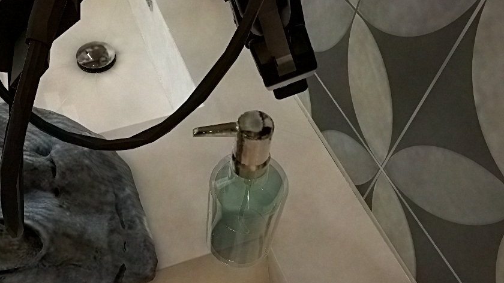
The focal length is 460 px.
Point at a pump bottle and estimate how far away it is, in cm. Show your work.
Location: (252, 228)
Opposite edges: (207, 208), (281, 215)
Apparent span = √((281 − 207)² + (215 − 208)²) = 74 px
Real span ≈ 6.7 cm
Distance from the camera = focal length × real span / apparent span = 460 × 6.7 / 74 = 41.6 cm
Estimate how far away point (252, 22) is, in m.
0.138
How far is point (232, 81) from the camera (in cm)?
62.4
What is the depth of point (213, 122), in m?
0.582
